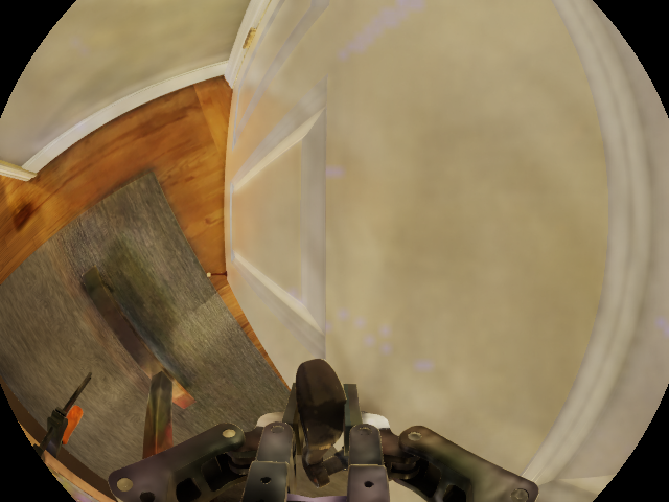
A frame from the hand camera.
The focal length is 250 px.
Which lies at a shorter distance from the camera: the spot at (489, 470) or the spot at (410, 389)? spot at (489, 470)
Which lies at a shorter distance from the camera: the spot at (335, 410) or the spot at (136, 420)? spot at (335, 410)
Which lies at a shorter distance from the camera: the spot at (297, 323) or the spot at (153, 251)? spot at (297, 323)
